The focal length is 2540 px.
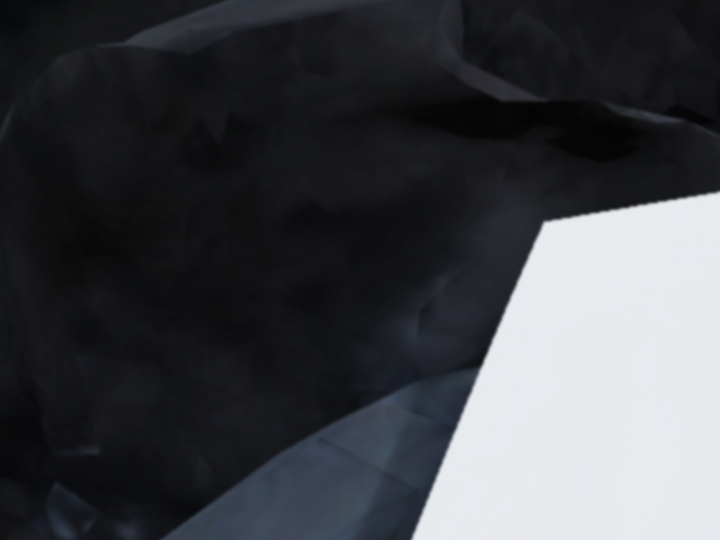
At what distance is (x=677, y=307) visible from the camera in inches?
7.50

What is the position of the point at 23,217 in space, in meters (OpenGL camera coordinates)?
(-0.033, 0.005, -0.245)

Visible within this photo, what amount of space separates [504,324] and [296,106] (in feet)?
0.107

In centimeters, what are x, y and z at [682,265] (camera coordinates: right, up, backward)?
(2.4, 0.0, -19.4)

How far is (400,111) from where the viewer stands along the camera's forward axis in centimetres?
22.6

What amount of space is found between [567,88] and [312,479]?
7.9 centimetres

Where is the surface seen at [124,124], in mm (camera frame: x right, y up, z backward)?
(-21, 13, -225)

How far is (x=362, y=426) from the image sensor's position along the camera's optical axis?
0.217 metres

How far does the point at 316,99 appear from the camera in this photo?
8.72 inches

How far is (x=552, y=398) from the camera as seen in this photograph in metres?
0.191

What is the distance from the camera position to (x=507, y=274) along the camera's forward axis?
0.241 m

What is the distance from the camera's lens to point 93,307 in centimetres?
24.4

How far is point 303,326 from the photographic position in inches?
9.47

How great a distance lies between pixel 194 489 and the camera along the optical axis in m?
0.250
